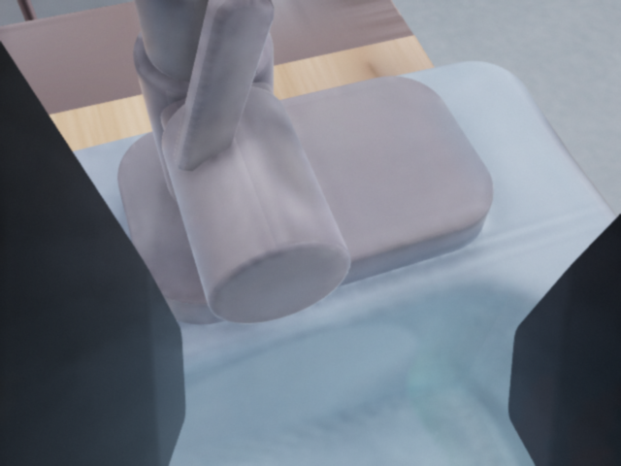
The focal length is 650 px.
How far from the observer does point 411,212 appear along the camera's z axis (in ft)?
0.513

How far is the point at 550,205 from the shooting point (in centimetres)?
17.2

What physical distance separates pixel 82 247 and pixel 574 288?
4.3cm

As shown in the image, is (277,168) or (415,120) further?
(415,120)

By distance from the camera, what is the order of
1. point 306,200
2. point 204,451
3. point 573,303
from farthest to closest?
point 204,451 → point 306,200 → point 573,303

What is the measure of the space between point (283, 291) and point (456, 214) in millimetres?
61

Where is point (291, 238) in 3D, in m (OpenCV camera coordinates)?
(-0.003, 0.001, 0.101)

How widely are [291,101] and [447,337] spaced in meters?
0.077

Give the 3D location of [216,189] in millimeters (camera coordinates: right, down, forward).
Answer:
(-15, -7, 107)

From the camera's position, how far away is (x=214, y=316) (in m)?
0.147

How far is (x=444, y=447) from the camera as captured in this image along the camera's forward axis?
192 millimetres

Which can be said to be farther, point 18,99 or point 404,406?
point 404,406

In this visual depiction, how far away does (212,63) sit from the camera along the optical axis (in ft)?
0.308

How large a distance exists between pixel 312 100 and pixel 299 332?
0.063 metres

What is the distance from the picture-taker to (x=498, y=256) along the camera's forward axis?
6.41 inches

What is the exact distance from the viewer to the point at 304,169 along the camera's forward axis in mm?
113

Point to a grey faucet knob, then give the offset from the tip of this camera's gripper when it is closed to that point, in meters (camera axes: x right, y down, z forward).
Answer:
(256, 161), offset (-0.013, -0.028, 0.030)

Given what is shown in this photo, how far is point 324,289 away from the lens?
117 mm
